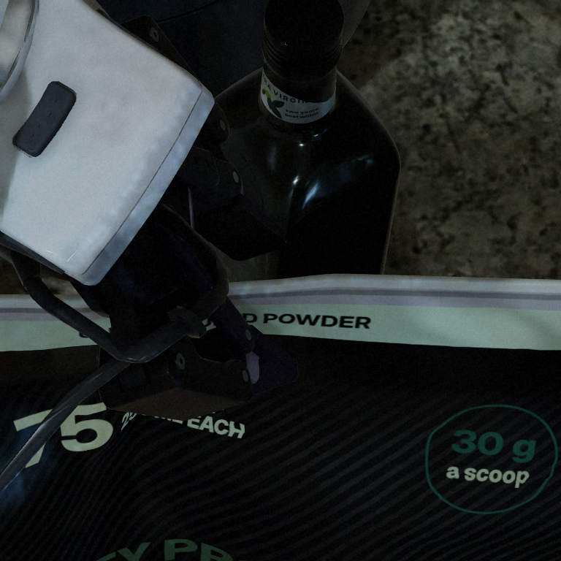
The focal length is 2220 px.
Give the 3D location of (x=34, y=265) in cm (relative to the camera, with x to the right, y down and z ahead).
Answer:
(-7.1, -0.4, 63.7)

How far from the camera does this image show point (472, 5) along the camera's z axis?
4.074 ft

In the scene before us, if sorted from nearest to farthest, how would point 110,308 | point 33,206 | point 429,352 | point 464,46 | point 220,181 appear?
point 33,206 < point 110,308 < point 220,181 < point 429,352 < point 464,46

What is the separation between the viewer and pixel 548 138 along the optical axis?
1.203 metres

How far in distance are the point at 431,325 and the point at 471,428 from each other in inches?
2.22

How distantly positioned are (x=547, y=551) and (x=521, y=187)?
0.347m

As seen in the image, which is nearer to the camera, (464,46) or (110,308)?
(110,308)

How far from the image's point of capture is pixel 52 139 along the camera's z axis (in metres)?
0.600

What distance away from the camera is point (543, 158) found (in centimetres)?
119.7

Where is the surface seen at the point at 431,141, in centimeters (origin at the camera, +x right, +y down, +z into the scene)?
(8.1, -7.5, 119.9)

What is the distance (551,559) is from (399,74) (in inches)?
15.92

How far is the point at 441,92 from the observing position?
1.214m

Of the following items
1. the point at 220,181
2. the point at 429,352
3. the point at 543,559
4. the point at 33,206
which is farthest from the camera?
the point at 543,559

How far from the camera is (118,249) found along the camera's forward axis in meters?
0.601

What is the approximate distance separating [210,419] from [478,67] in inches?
16.81

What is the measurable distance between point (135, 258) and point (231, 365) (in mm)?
56

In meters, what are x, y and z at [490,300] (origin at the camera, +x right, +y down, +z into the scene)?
(0.075, 0.007, 0.798)

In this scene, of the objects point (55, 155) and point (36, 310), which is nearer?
point (55, 155)

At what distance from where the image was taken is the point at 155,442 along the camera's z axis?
2.858ft

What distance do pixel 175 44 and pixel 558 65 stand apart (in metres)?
0.273

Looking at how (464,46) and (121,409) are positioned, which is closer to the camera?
(121,409)

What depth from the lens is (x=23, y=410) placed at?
83.4 centimetres

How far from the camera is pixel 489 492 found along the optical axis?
2.813 feet
